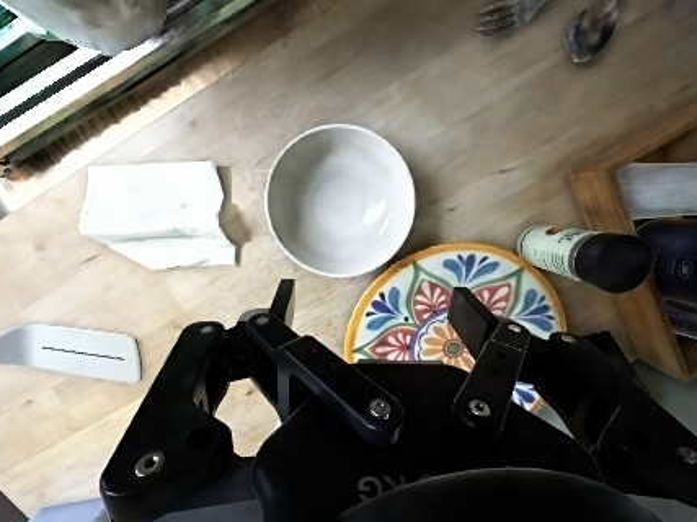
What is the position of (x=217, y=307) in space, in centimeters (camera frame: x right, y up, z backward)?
(-15.7, -5.6, -35.6)

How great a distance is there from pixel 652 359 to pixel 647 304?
0.09m

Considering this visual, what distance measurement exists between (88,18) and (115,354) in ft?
1.16

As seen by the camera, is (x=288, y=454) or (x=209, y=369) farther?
(x=209, y=369)

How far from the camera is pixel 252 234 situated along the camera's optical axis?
0.34 m

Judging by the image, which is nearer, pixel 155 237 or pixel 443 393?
pixel 443 393

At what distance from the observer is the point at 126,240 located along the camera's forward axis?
32.6 centimetres

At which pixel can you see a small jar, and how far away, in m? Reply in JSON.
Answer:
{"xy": [550, 248], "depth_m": 0.287}

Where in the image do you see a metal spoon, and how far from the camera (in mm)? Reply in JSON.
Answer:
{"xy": [590, 41], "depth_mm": 302}

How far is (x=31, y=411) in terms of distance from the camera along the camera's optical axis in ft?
1.25

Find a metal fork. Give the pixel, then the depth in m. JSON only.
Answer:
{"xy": [523, 10], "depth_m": 0.295}

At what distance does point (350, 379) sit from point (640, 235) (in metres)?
0.41

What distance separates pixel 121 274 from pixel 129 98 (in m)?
0.21

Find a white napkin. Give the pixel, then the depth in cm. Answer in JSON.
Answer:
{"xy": [134, 211], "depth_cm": 30.9}

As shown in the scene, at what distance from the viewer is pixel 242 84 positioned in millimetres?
308

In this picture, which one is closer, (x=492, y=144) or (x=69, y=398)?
(x=492, y=144)

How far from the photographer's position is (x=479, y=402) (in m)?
0.08

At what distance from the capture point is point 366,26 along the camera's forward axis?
0.982 ft

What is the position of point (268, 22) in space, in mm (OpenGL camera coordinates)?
(-94, 280, -346)

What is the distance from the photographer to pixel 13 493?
404 millimetres

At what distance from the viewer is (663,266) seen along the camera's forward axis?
11.56 inches

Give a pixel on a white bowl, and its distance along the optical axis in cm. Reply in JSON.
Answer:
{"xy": [356, 176], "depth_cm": 31.9}

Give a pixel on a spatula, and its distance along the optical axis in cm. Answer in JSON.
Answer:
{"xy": [36, 349], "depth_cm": 35.9}
